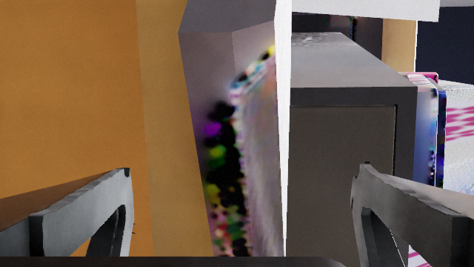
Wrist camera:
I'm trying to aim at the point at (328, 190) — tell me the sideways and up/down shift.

Right: 2.2 inches, down: 3.9 inches.

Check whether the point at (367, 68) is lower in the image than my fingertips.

No.

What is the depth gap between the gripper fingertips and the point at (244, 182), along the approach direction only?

Approximately 0.2 inches.

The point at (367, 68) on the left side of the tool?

No.

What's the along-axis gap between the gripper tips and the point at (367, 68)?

Approximately 9.8 inches.

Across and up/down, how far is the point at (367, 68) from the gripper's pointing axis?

Right: 3.7 inches, down: 2.0 inches.

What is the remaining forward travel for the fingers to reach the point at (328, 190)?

Approximately 6.3 inches.

